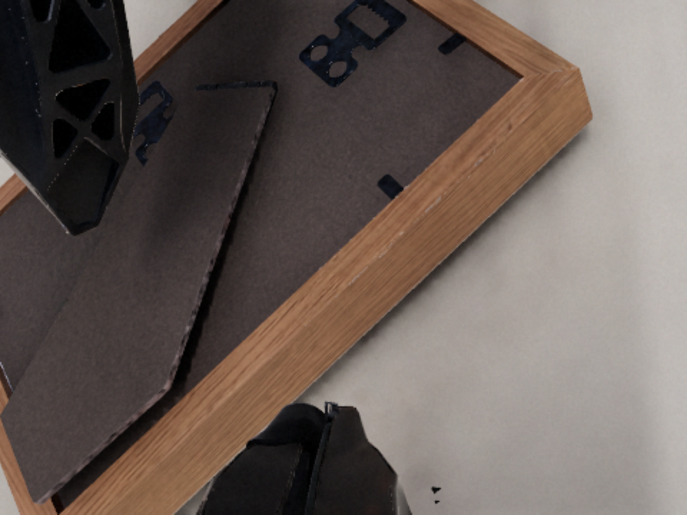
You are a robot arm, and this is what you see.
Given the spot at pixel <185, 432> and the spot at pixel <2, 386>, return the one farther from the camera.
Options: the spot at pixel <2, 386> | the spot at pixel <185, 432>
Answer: the spot at pixel <2, 386>
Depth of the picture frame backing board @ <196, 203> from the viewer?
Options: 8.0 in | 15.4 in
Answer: 8.0 in
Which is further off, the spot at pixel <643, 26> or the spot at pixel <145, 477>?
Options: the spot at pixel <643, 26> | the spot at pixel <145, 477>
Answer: the spot at pixel <643, 26>
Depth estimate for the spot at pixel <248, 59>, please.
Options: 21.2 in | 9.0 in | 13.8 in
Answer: 9.0 in
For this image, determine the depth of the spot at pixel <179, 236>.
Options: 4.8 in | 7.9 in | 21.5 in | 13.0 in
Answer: 7.9 in
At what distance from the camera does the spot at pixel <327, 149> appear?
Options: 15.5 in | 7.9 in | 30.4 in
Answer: 7.9 in
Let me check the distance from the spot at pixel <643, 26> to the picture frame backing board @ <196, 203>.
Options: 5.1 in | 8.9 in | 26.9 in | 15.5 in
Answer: 5.1 in
